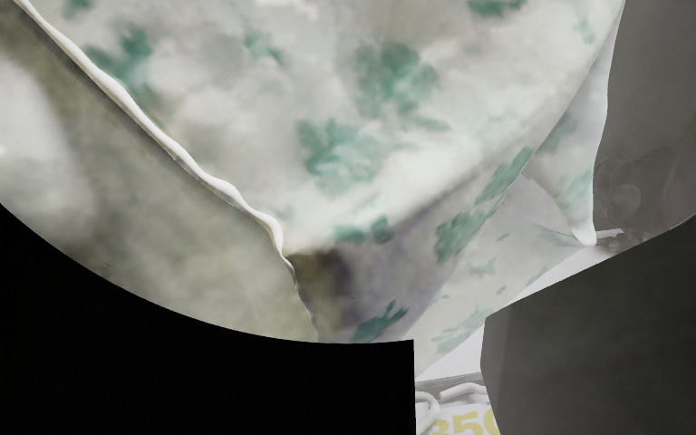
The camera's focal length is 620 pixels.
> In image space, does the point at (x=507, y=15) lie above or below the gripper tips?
above
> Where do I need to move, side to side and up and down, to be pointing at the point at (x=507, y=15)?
2.9 cm right / 5.7 cm up
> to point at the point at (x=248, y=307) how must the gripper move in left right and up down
1.5 cm left / 0.2 cm up
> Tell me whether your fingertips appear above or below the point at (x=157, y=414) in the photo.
above
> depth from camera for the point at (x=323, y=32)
9.6 cm
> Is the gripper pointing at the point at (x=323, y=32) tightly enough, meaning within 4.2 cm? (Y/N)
N
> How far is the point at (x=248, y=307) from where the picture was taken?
12.2 cm
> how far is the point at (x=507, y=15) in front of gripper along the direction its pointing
0.9 cm
